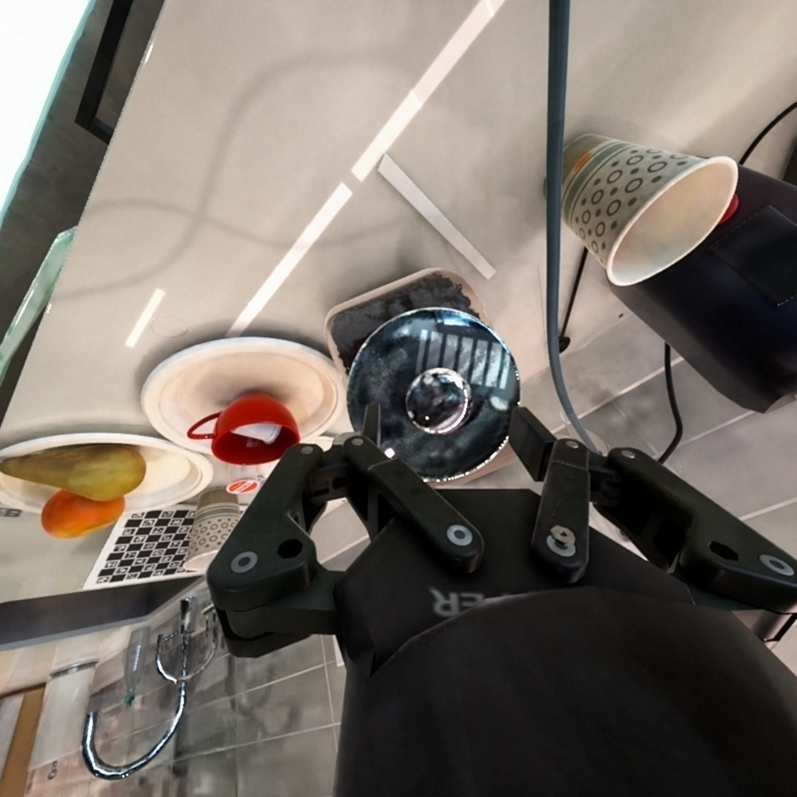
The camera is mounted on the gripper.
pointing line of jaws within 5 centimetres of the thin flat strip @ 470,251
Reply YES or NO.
NO.
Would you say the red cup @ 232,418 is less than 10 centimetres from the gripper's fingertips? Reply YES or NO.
NO.
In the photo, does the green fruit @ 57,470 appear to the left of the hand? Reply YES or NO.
YES.
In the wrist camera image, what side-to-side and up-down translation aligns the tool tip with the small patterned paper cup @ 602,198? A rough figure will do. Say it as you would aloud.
Thirteen centimetres right, twelve centimetres up.
